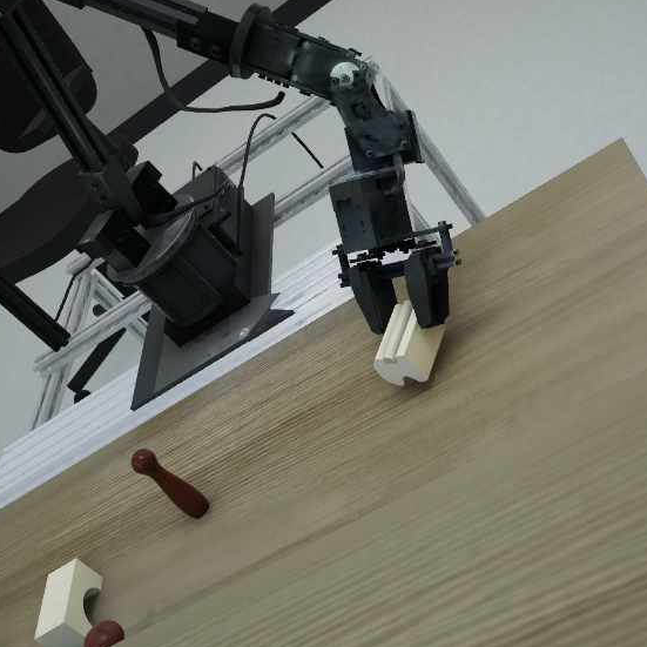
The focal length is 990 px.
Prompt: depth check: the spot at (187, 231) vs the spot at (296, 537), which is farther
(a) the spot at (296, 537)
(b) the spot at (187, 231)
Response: (b) the spot at (187, 231)

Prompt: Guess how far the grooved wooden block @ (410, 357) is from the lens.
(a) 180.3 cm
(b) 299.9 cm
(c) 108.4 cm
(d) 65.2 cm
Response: (d) 65.2 cm

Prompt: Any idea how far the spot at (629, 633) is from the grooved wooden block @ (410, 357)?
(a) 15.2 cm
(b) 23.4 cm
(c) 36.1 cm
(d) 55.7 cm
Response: (c) 36.1 cm

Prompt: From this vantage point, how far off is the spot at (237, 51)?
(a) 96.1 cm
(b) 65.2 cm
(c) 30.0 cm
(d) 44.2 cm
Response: (b) 65.2 cm

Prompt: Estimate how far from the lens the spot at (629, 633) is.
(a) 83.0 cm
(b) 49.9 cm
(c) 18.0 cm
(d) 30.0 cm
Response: (d) 30.0 cm

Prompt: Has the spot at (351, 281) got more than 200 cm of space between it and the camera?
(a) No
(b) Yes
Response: (a) No

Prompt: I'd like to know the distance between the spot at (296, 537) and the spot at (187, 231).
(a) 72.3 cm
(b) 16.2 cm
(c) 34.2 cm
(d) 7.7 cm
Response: (c) 34.2 cm

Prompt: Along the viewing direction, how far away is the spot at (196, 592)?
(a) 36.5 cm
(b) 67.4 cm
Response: (b) 67.4 cm

